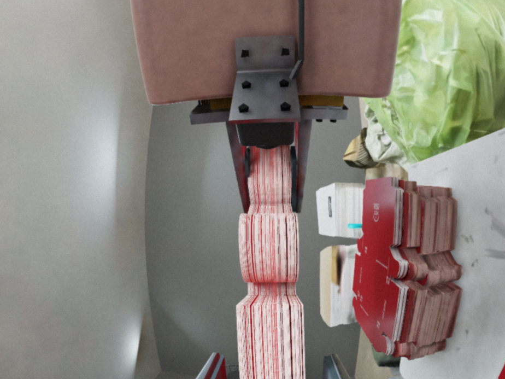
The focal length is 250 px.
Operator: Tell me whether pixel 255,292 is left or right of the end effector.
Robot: left
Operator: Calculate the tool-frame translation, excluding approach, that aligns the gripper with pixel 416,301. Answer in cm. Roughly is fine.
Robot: right: 25 cm / down: 7 cm
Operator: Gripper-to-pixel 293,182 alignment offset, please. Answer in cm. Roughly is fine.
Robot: right: 1 cm / up: 11 cm
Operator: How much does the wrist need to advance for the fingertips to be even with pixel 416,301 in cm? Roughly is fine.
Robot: 27 cm
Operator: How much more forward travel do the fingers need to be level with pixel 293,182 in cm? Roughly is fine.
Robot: 4 cm
